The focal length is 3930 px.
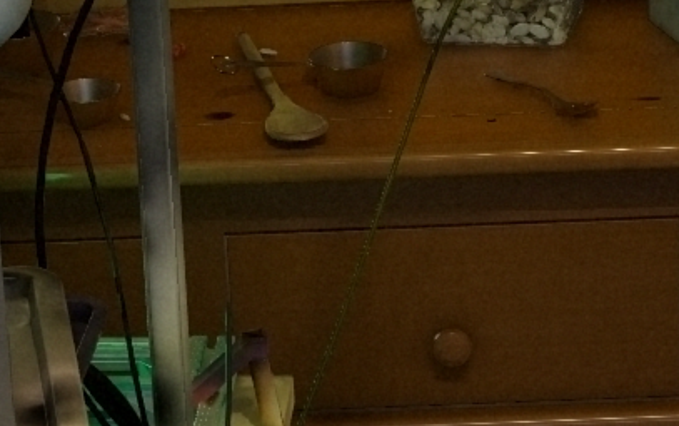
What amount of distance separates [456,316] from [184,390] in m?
0.60

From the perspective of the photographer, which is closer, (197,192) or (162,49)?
(162,49)

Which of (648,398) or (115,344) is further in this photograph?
(648,398)

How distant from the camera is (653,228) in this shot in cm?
344.9

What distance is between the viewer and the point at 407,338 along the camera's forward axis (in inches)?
137.45

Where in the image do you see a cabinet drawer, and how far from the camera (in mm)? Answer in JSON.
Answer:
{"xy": [502, 308], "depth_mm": 3479}

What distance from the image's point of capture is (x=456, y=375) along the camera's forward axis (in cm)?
350.4

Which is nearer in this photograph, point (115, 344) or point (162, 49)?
point (162, 49)

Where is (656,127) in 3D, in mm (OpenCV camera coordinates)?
(273, -73, 3389)

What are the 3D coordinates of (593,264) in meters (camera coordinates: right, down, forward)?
(0.223, 0.046, 3.462)

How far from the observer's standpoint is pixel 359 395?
3.51m

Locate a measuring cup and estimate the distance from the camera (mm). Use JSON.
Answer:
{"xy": [354, 76], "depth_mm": 3472}

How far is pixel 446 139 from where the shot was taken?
11.111ft

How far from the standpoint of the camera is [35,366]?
2.82 meters

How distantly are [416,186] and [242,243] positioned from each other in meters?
0.16

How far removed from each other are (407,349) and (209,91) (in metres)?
0.29

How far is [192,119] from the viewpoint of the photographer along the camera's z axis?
136.27 inches

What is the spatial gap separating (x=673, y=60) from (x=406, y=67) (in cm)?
24.1

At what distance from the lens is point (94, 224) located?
11.336 feet
